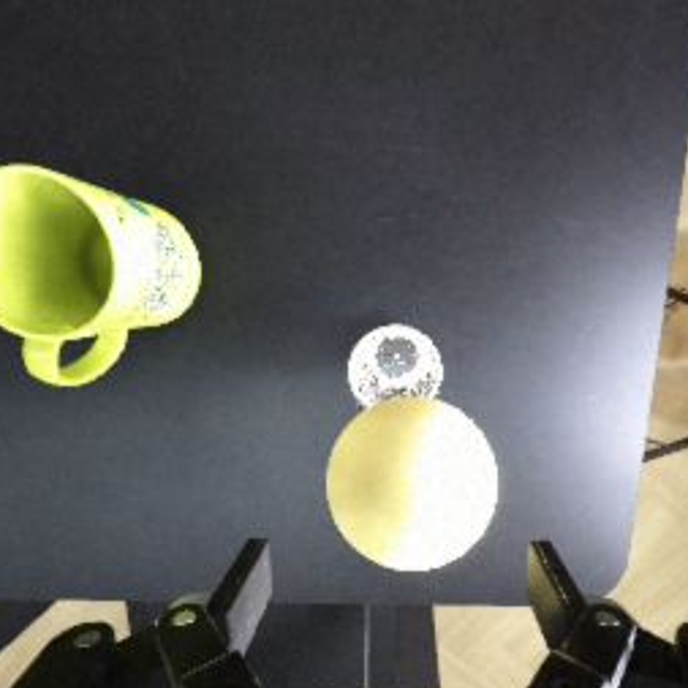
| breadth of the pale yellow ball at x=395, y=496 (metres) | 0.068 |
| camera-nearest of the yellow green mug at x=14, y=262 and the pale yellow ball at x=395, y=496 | pale yellow ball |
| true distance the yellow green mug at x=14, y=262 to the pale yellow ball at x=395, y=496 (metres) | 0.268 |
